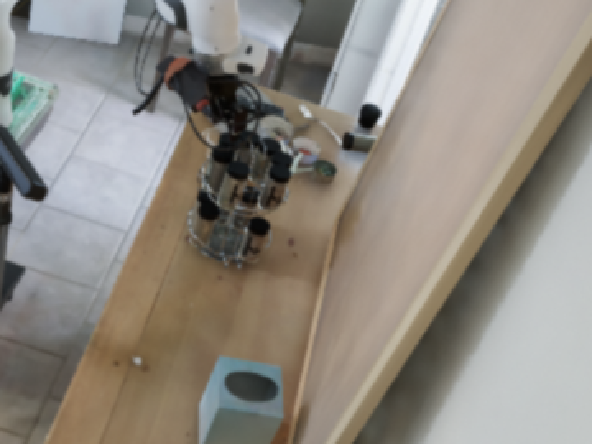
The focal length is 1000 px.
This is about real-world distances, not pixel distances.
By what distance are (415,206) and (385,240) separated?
13.3cm

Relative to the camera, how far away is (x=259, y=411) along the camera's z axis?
5.261ft

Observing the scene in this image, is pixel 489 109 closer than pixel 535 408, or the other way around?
pixel 535 408

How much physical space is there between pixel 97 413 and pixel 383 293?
0.561 metres

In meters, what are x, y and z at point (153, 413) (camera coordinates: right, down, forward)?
(-0.246, 0.332, 1.704)

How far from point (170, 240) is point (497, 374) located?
1.092 meters

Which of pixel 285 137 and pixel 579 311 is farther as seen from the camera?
pixel 285 137

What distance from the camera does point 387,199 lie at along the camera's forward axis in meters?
1.721

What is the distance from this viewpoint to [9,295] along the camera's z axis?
2.826 metres

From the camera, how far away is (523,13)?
4.224 feet

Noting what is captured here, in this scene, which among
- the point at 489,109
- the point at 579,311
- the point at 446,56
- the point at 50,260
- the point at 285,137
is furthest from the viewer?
the point at 50,260

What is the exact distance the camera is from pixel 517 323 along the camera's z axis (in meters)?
1.077

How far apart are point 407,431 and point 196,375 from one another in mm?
512

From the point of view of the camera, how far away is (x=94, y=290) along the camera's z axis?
10.237 ft

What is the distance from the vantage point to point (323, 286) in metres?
2.044

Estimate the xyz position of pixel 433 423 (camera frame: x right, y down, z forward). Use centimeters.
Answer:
(17.7, 25.9, 128.6)

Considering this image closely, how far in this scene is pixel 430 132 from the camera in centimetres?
158.4
